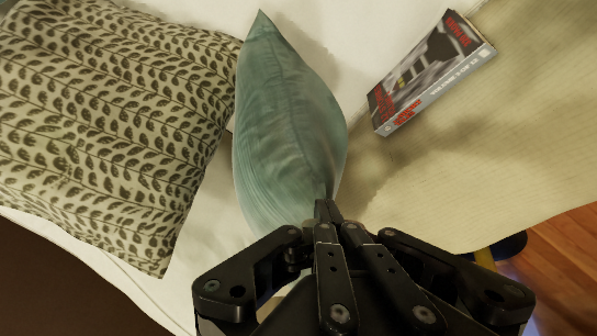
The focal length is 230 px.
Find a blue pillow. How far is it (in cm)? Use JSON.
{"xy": [278, 124], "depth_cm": 24.5}
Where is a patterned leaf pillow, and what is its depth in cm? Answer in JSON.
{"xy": [59, 85], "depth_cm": 33.4}
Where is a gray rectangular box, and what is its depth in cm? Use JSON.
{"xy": [432, 60], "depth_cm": 33.1}
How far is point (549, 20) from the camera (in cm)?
24.1
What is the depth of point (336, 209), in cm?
14.9
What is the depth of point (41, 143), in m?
0.32
